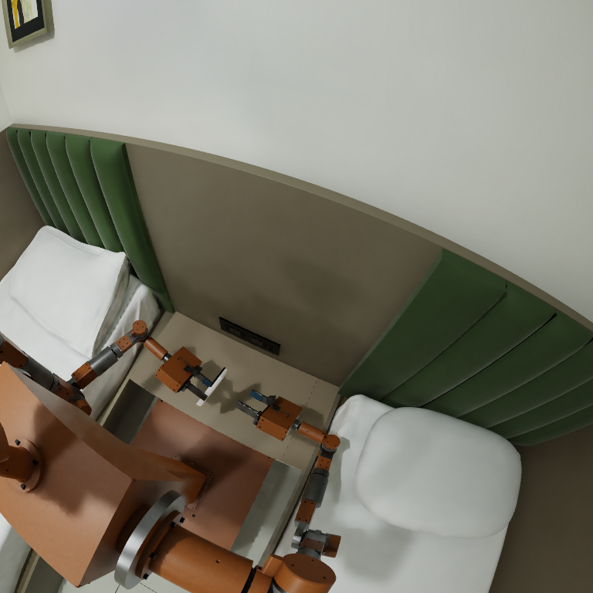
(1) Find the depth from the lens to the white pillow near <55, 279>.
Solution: 97.9 cm
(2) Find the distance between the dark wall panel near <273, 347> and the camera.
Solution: 115.1 cm
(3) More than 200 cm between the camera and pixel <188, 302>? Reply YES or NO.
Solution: NO
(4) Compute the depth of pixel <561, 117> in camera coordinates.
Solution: 27.4 cm
